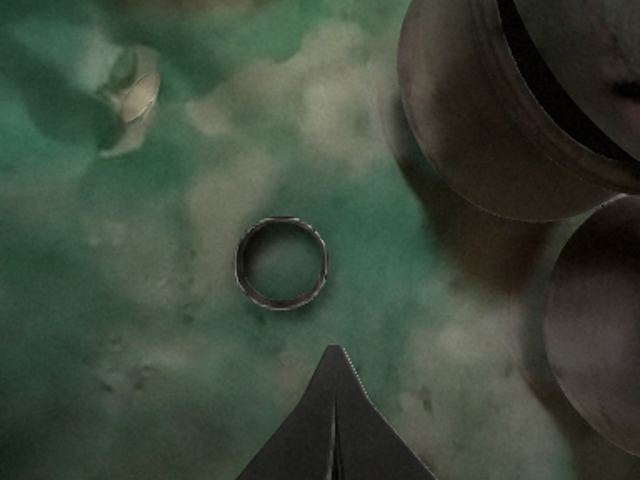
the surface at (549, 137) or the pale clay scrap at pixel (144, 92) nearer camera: The surface at (549, 137).
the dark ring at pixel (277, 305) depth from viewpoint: 20.3 cm.
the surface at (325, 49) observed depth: 22.8 cm.
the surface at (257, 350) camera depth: 22.2 cm.
